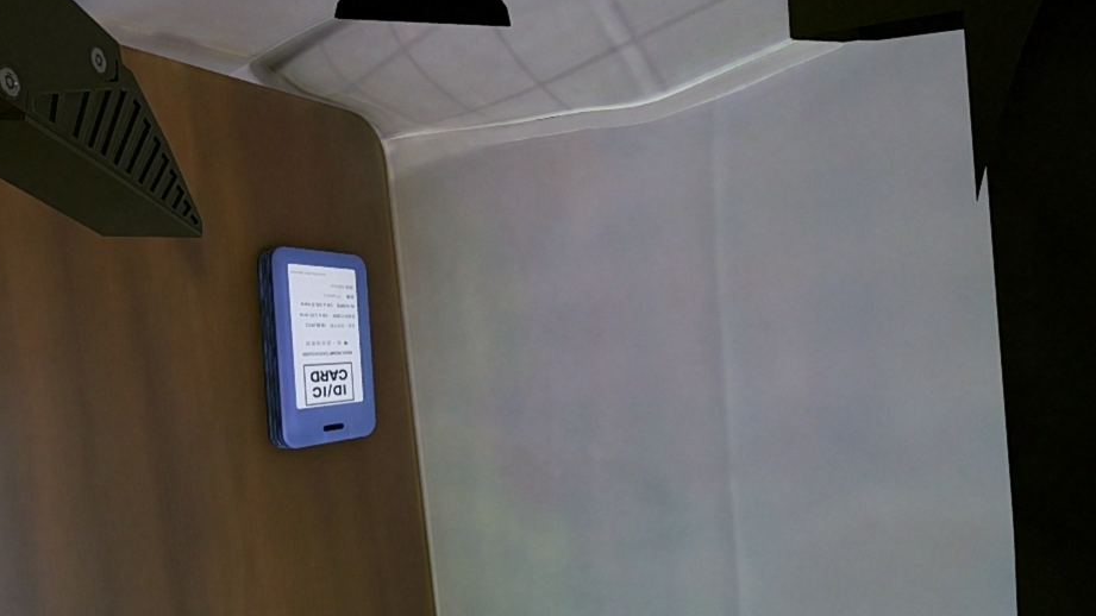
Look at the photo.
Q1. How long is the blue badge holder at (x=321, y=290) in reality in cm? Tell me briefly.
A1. Looks like 11.0 cm.

